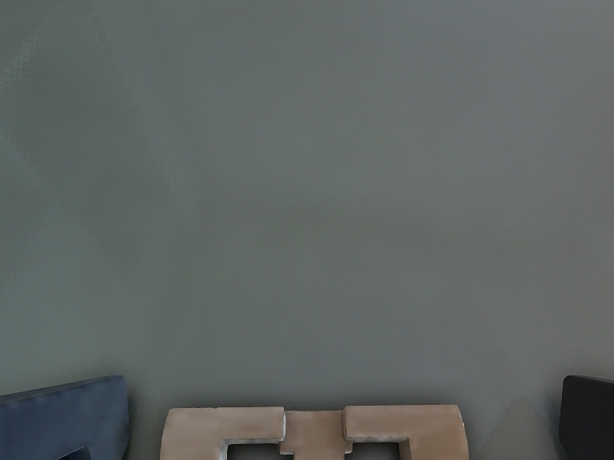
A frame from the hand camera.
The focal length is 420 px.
The camera depth at the point at (548, 378) is 9.4 cm.
In this image, the depth of the point at (5, 274) is roughly 10.6 cm.
Out of the point at (393, 97) and the point at (364, 425), the one further from the camera is the point at (393, 97).
The z-distance from the camera to the point at (540, 62) is 15.2 cm.
The image puts the point at (109, 82) at a depth of 14.3 cm.
